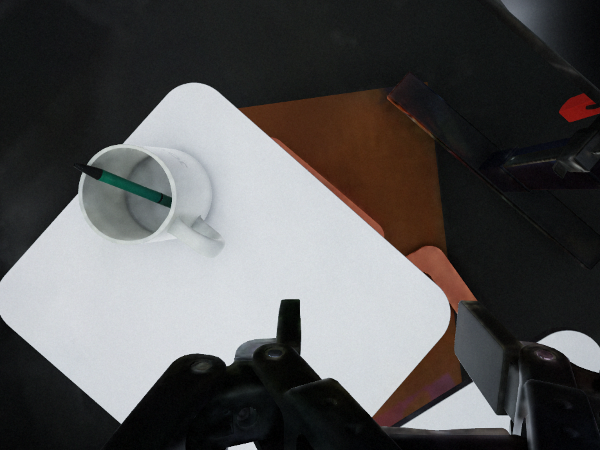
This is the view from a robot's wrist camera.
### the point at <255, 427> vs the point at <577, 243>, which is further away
the point at <577, 243>

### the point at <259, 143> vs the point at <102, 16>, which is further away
the point at <102, 16>

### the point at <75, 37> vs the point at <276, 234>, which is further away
the point at <75, 37>

